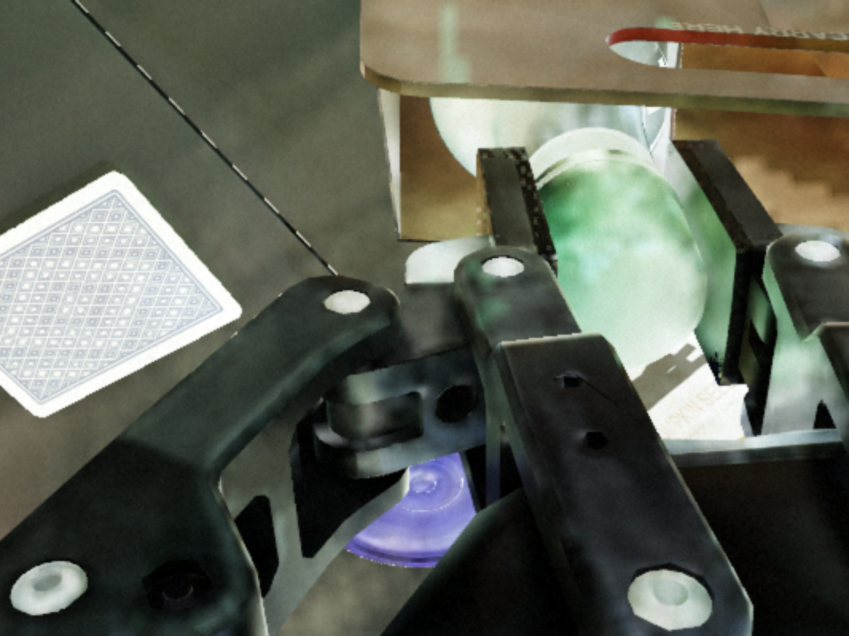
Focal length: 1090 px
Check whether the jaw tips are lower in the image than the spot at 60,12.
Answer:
Yes.
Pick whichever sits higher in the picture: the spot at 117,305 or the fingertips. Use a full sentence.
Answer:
The fingertips are higher in the picture.
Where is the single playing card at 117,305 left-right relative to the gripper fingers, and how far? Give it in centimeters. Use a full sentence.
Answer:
The arm's lateral step to align the jaws with the single playing card at 117,305 is 12.1 centimeters to the left.
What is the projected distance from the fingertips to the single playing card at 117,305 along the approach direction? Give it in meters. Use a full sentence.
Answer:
The forward distance from the fingertips along the tool axis to the single playing card at 117,305 is 0.153 meters.
